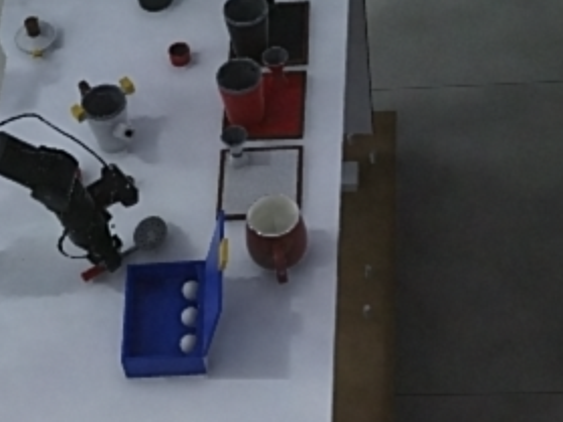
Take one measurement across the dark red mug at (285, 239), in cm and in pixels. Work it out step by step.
True span ~ 9.1 cm
Opposite edges: (246, 239), (308, 239)
Apparent span = 308 - 246 = 62 px
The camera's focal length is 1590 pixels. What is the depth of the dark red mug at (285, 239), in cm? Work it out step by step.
Distance = focal length * true span / apparent span = 1590 * 9.1 / 62 = 233.4 cm
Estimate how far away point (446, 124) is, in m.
3.451
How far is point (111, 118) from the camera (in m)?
2.464
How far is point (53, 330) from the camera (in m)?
2.379
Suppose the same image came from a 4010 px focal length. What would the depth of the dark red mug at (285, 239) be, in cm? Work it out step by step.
Distance = focal length * true span / apparent span = 4010 * 9.1 / 62 = 588.6 cm
